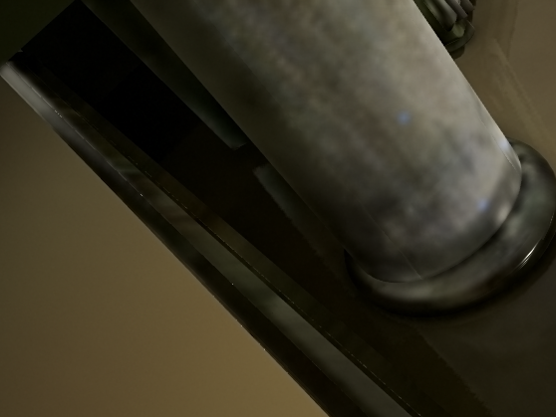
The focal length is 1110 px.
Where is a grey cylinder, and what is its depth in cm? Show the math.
Position in the image: (360, 65)
Edges: (266, 158), (426, 20)
Size in the image = sqrt((426 - 266)^2 + (158 - 20)^2) = 211 px
Physical size ≈ 12.5 cm
Depth = focal length * physical size / size in the image = 1110 * 12.5 / 211 = 65.8 cm
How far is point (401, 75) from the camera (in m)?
0.63
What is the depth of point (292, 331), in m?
0.59
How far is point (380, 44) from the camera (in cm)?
61.6
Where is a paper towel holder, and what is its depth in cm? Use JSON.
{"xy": [499, 268], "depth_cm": 67.7}
